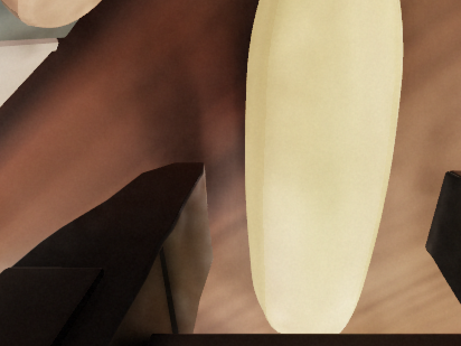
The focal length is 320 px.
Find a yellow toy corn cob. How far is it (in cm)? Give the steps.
Position in the image: (304, 272)
Endpoints: (245, 143), (393, 148)
Apparent size = √((393 − 245)² + (148 − 143)²) = 148 px
Real size ≈ 2.8 cm
Distance = focal length × real size ÷ apparent size = 320 × 2.8 ÷ 148 = 6.1 cm
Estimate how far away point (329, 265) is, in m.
0.064
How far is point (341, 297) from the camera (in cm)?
7.0
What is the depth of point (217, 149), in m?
0.083
